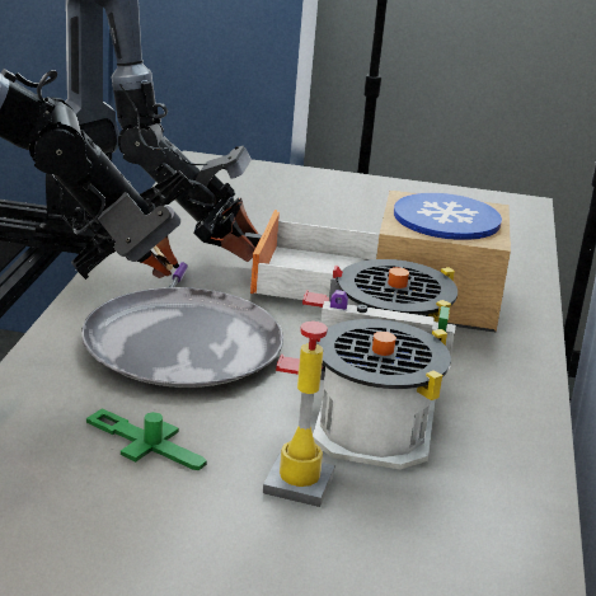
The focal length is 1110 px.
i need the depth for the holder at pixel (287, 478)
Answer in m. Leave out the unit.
1.16
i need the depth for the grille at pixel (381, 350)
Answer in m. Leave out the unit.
1.22
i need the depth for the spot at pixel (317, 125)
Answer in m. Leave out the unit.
2.83
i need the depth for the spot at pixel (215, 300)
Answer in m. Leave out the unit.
1.53
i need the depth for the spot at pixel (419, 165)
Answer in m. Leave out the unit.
2.83
